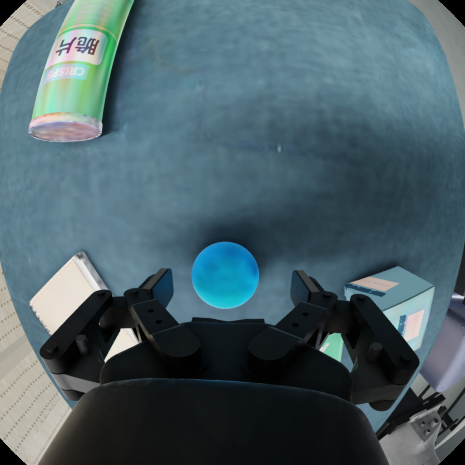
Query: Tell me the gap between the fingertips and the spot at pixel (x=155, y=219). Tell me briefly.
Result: My estimate: 8.4 cm.
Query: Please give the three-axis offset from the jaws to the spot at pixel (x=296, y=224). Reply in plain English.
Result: To get to the spot at pixel (x=296, y=224): 5.4 cm to the right, 3.6 cm up and 3.2 cm forward.
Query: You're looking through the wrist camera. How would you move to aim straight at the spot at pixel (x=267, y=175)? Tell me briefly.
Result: Move 2.8 cm to the right and 7.6 cm up.
